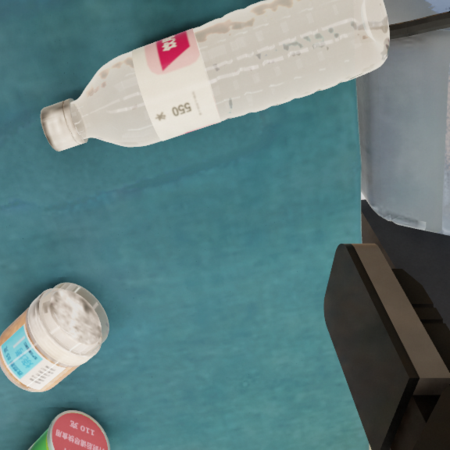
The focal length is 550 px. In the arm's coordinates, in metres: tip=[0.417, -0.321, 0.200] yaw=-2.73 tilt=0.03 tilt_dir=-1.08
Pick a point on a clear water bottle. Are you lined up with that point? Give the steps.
Clear water bottle: at (230, 47)
Where the gripper would land: above the picture
Offset right in the picture ≈ 0.051 m
Offset up in the picture ≈ -0.017 m
Picture right, in the arm's axes = (cos(yaw), sin(yaw)) = (cos(-2.73), sin(-2.73)) = (-0.916, -0.400)
Picture up, in the arm's axes = (-sin(yaw), cos(yaw)) = (0.400, -0.916)
Move = offset right * picture right + offset up * picture up = 0.051 * (-0.916, -0.400) + (-0.017) * (0.400, -0.916) = (-0.054, -0.005) m
New position = tip + move = (0.417, -0.321) + (-0.054, -0.005) = (0.363, -0.326) m
Length of the move = sqrt((-0.054)^2 + (-0.005)^2) = 0.054 m
Lined up (within 0.02 m)? 0.054 >= 0.02, so no
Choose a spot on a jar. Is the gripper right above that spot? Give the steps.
Jar: at (28, 375)
Where the gripper would land: above the picture
Offset right in the picture ≈ -0.100 m
Offset up in the picture ≈ -0.288 m
Picture right, in the arm's axes = (cos(yaw), sin(yaw)) = (cos(-2.73), sin(-2.73)) = (-0.916, -0.400)
Picture up, in the arm's axes = (-sin(yaw), cos(yaw)) = (0.400, -0.916)
Move = offset right * picture right + offset up * picture up = -0.100 * (-0.916, -0.400) + (-0.288) * (0.400, -0.916) = (-0.024, 0.304) m
New position = tip + move = (0.417, -0.321) + (-0.024, 0.304) = (0.393, -0.017) m
Length of the move = sqrt((-0.024)^2 + 0.304^2) = 0.305 m
Lined up (within 0.02 m)? 0.305 >= 0.02, so no
